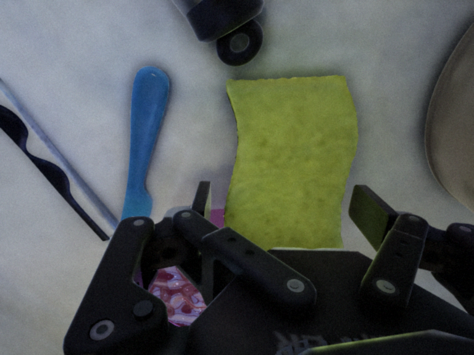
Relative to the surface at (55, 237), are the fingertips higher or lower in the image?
higher
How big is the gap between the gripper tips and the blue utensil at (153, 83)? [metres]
0.102
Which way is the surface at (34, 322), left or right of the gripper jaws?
left
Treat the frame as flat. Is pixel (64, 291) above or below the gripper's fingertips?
below
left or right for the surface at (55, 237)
left
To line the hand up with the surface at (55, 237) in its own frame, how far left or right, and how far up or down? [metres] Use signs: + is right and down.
(-0.192, 0.073)
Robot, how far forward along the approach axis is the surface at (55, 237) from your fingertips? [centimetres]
5.0
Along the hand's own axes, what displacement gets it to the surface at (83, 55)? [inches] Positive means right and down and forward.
(-4.8, -3.1, 1.0)
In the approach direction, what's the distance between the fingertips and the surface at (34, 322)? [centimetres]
5.0
